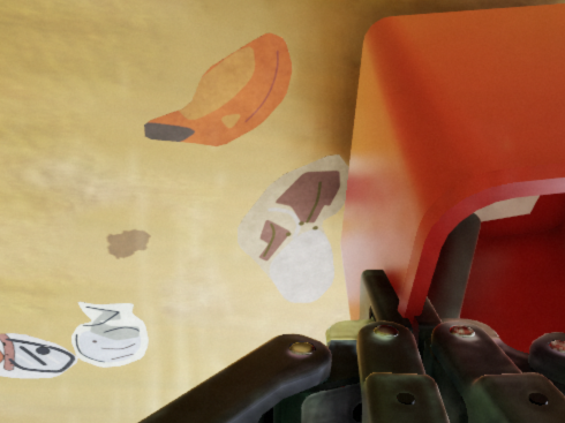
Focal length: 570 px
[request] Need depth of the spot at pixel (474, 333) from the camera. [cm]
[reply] 11.8
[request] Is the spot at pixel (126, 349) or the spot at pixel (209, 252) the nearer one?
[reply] spot at pixel (209, 252)
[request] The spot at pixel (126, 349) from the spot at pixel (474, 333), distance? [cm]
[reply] 23.8
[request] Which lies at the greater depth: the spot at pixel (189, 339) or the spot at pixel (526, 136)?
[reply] spot at pixel (189, 339)
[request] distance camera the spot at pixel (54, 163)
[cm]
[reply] 22.5
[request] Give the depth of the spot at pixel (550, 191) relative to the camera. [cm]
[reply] 10.8
